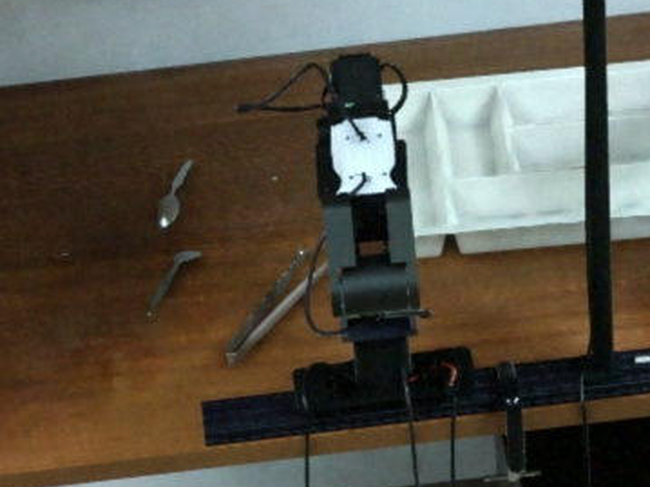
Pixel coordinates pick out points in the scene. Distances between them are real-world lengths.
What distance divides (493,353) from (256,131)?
565 millimetres

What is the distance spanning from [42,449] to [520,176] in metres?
0.687

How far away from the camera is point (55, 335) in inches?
159.42

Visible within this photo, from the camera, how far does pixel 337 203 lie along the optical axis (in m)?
3.525

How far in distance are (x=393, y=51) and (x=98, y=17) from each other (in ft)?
1.252

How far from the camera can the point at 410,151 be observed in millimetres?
4301

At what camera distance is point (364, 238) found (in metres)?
3.564

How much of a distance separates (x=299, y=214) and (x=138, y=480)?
2.657 feet

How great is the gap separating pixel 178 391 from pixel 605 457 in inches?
24.69

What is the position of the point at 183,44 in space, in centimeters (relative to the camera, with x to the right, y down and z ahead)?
(-18.2, -25.6, 449.3)

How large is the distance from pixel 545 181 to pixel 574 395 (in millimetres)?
379

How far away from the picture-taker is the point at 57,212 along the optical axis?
4257 mm

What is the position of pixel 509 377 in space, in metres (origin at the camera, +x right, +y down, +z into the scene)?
(0.203, 0.148, 3.850)

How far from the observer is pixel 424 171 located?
4263mm

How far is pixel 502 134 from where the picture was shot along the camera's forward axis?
424.1 cm

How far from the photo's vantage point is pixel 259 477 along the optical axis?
16.114ft

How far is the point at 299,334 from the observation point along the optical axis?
4.014 metres

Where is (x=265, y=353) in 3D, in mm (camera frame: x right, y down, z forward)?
(-68, 126, 3988)
